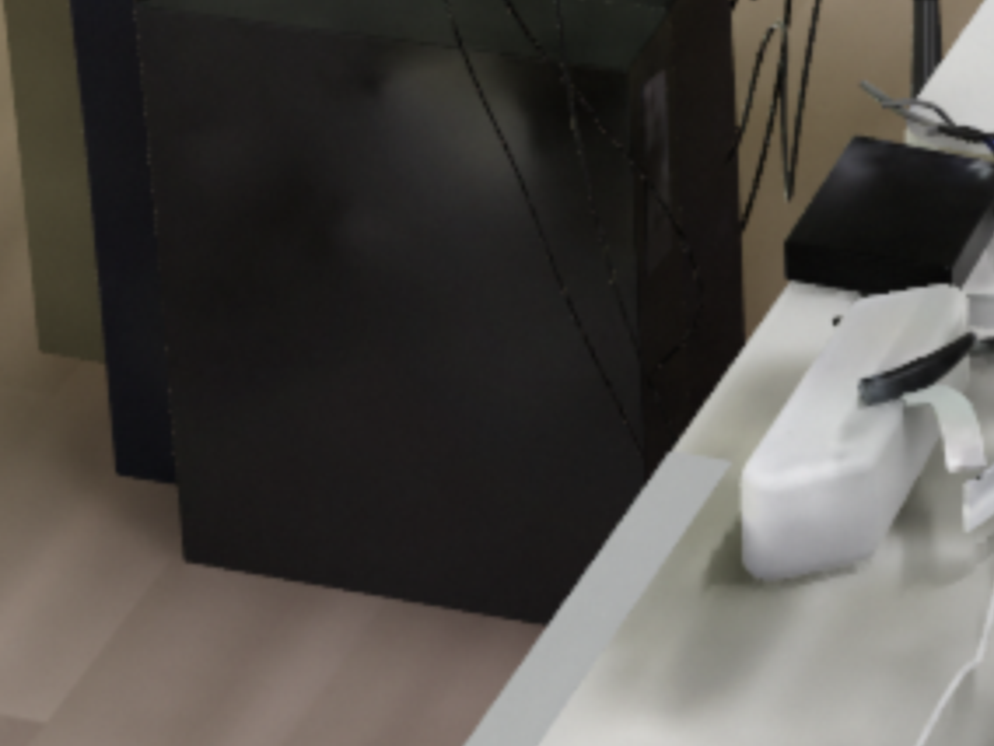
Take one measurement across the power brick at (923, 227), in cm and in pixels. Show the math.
Real size ≈ 10.2 cm
Opposite edges: (808, 204), (989, 240)
Size in the image = sqrt((989 - 808)^2 + (240 - 204)^2) = 185 px
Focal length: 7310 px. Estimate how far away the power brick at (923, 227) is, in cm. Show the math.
Distance = focal length * real size / size in the image = 7310 * 10.2 / 185 = 403.0 cm
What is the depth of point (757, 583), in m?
3.79
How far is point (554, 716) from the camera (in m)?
3.70
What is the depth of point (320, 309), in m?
4.99
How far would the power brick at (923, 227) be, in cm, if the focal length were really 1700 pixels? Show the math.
Distance = focal length * real size / size in the image = 1700 * 10.2 / 185 = 93.7 cm
